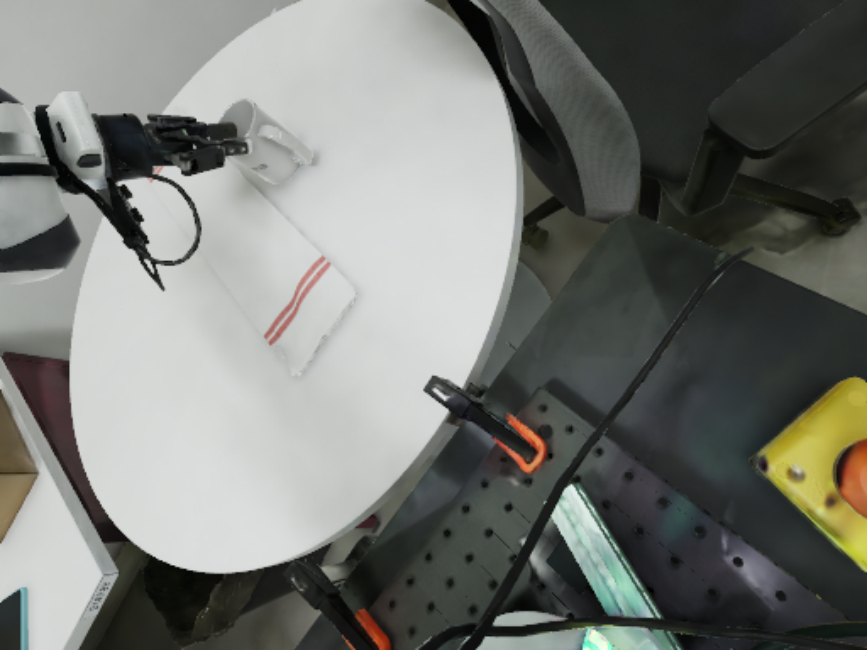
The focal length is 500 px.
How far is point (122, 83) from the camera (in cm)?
115.6
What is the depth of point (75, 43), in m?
1.064
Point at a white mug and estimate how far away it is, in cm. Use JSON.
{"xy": [273, 141], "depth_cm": 69.9}
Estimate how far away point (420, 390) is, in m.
0.551
